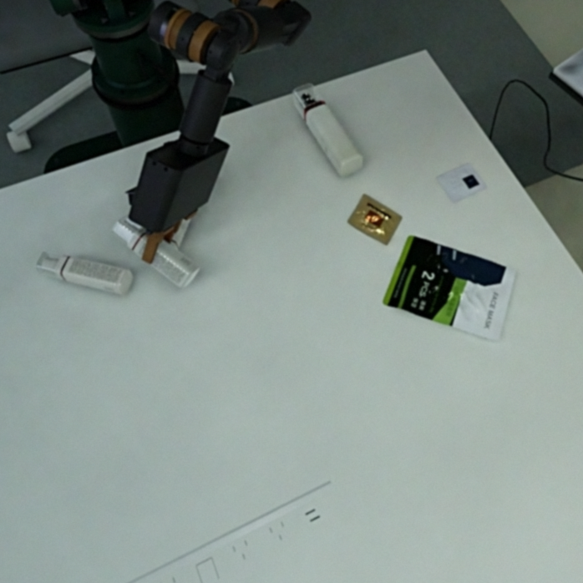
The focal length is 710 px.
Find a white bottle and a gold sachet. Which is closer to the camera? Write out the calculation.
White bottle: at (164, 257), depth ≈ 91.6 cm
Gold sachet: at (376, 227), depth ≈ 103.3 cm
Compare the depths: 91.6 < 103.3
Closer: white bottle
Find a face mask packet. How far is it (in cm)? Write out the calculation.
Location: (430, 271)
Endpoints: (395, 268), (507, 305)
Apparent size = √((507 - 395)² + (305 - 268)²) = 118 px
Real size ≈ 16.4 cm
Depth = focal length × real size / apparent size = 710 × 16.4 / 118 = 98.7 cm
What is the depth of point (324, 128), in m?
1.079
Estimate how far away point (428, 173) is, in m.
1.099
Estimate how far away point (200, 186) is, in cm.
90.5
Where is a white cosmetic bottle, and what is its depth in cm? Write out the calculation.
Location: (115, 278)
Endpoints: (57, 265), (131, 283)
Apparent size = √((131 - 57)² + (283 - 265)²) = 76 px
Real size ≈ 9.5 cm
Depth = focal length × real size / apparent size = 710 × 9.5 / 76 = 88.8 cm
